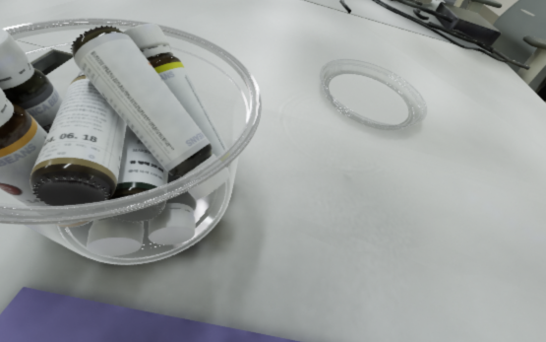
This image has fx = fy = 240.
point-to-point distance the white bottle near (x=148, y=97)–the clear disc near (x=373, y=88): 10.1 inches
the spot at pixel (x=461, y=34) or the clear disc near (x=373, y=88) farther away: the spot at pixel (x=461, y=34)
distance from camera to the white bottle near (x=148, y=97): 4.1 inches
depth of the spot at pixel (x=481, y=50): 17.7 inches
